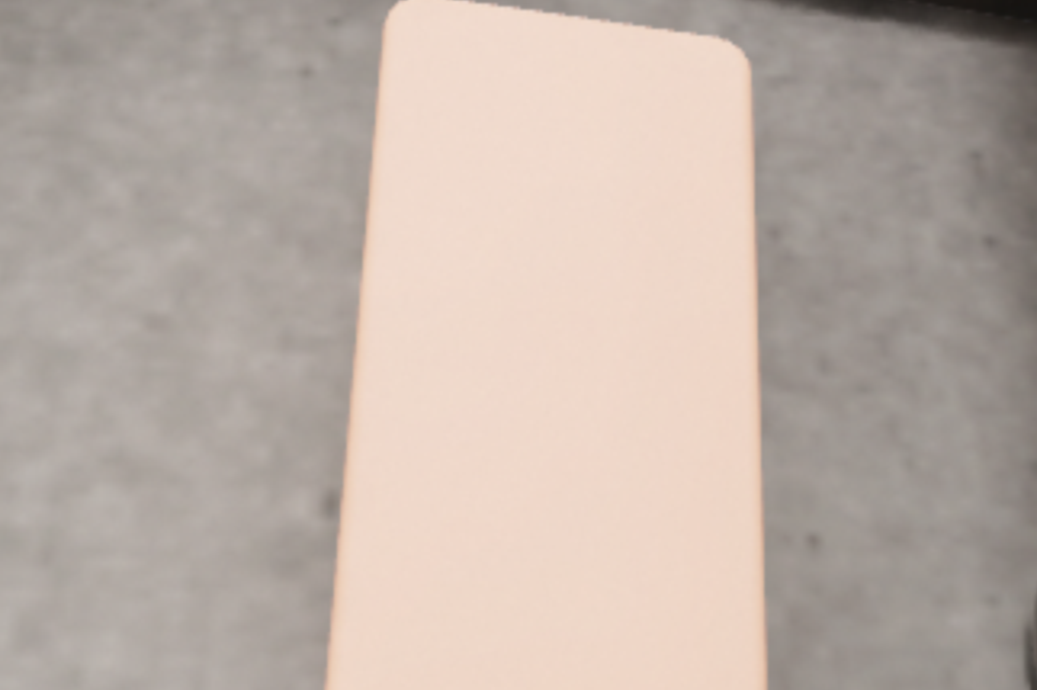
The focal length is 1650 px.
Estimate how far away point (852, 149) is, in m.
0.562
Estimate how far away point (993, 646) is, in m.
0.483
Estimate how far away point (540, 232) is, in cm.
46.3
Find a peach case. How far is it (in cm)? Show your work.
Pixel: (502, 518)
Edge pixels: (353, 373), (756, 373)
Size in the image = 756 - 353 = 403 px
True size ~ 10.9 cm
Distance = focal length * true size / size in the image = 1650 * 10.9 / 403 = 44.6 cm
